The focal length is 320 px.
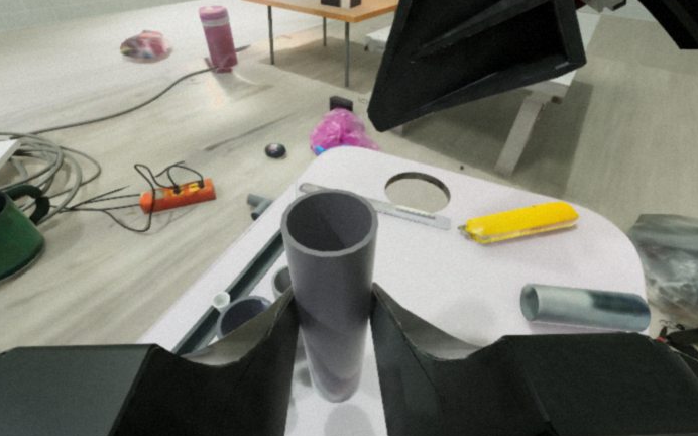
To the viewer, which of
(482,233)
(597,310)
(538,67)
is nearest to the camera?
(538,67)

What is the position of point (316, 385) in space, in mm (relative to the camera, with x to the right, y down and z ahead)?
(-19, 95, 180)

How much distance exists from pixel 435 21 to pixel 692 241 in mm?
743

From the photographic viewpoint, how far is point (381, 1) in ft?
4.07

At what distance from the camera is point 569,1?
0.286ft

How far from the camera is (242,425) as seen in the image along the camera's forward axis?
68mm

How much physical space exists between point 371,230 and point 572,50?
0.265ft

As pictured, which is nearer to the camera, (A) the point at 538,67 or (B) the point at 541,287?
(A) the point at 538,67

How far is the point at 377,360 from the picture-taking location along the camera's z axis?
5.05 inches

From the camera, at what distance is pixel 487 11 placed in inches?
4.15

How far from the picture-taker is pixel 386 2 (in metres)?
1.23

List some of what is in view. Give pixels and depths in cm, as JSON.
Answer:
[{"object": "yellow utility knife", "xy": [502, 229], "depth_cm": 34.5}, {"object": "orange table", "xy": [375, 7], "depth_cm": 115.8}, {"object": "green mug", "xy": [0, 253], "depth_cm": 56.2}, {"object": "low bench", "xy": [557, 85], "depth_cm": 65.8}, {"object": "pink flask", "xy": [223, 39], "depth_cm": 132.7}, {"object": "pipe", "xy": [322, 224], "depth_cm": 12.8}]

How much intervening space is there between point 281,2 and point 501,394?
143.3cm

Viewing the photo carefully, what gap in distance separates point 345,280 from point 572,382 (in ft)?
0.25

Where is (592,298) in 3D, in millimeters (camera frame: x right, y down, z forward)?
(202, 67, 265)

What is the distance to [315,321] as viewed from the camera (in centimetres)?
12.4

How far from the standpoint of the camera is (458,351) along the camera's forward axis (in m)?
0.07
